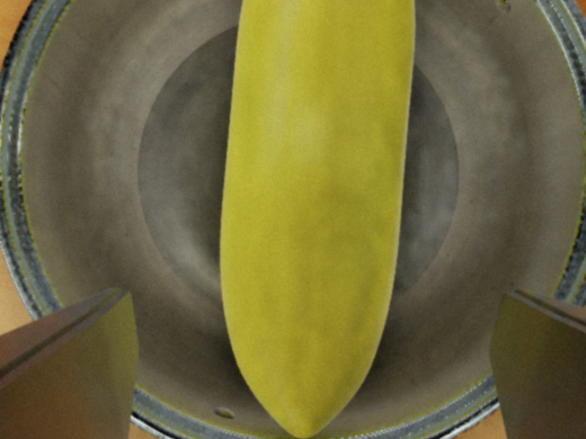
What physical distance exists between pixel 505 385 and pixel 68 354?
0.177ft

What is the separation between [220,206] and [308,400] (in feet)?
0.156

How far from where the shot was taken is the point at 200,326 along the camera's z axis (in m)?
0.174

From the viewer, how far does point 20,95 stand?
0.486 ft

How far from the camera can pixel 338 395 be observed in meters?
0.143

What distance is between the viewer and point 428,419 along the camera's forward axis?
147mm

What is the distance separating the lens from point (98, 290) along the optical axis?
0.168 m

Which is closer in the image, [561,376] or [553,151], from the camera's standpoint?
[561,376]

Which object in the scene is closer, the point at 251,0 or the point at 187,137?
the point at 251,0

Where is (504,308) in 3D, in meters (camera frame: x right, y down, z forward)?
(0.024, 0.010, 0.110)

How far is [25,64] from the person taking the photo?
0.487ft

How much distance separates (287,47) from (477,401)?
61 millimetres

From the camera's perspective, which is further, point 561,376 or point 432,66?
point 432,66

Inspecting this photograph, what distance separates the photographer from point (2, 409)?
0.203 ft

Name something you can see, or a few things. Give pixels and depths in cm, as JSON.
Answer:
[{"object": "yellow banana", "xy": [310, 216], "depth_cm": 14.8}]

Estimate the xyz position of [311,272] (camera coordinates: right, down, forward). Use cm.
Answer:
(0.3, 0.8, 14.6)

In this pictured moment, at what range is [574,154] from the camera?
15.5cm

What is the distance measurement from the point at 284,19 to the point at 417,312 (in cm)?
6.2
